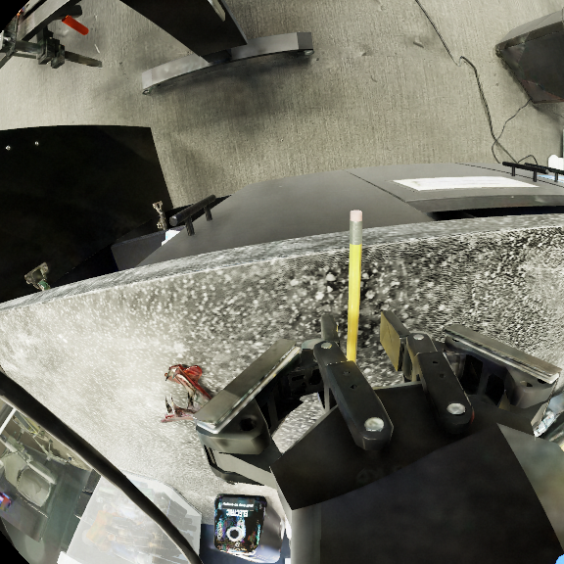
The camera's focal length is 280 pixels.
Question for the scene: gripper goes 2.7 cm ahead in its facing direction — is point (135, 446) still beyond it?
Yes
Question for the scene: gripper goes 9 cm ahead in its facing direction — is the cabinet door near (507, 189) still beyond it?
Yes
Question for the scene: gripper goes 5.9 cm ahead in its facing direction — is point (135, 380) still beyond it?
No
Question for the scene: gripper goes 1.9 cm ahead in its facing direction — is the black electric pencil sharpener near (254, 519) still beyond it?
Yes
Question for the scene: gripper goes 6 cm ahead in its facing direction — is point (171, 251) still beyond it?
Yes
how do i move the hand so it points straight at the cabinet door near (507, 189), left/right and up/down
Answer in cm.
30.0 cm right, 12.1 cm up
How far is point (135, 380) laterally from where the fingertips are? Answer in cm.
19.7 cm left
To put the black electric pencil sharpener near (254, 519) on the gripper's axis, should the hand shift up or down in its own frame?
Down
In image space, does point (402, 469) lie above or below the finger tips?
Below
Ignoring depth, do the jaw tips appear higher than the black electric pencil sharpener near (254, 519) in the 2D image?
Yes
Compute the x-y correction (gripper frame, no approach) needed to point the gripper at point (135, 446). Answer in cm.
27.0 cm left, 21.6 cm down
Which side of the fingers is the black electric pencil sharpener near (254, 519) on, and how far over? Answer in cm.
11.6 cm left
